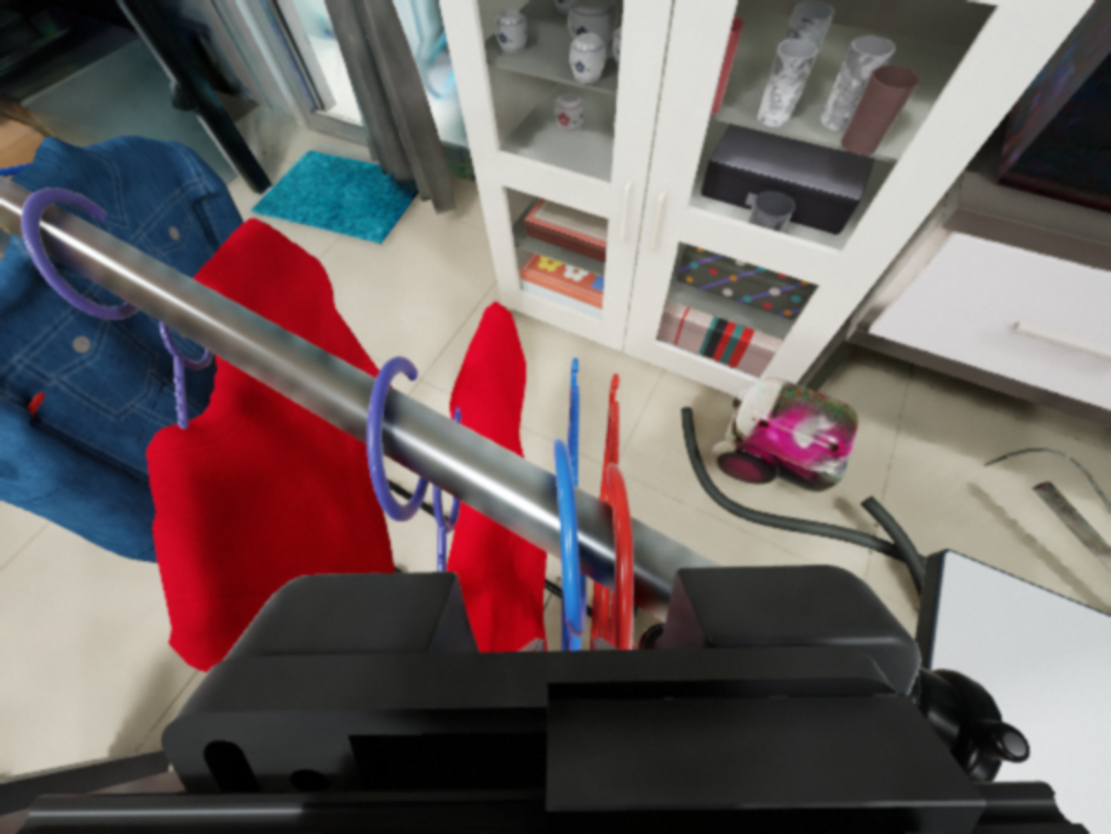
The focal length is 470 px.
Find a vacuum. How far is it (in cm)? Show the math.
Pixel: (792, 445)
Endpoints: (771, 481), (806, 387)
Size in pixels = √((806 − 771)² + (481 − 387)²) = 100 px
Physical size ≈ 22.0 cm
Distance = focal length × physical size / size in pixels = 470 × 22.0 / 100 = 103.4 cm
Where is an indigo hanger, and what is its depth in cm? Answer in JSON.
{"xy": [396, 509], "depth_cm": 16.8}
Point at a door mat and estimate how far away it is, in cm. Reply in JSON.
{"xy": [311, 198], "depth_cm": 166.7}
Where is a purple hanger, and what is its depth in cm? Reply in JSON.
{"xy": [46, 198], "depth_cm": 22.0}
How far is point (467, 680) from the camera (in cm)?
3.8
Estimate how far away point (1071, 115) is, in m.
0.558
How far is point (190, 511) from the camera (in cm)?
26.6
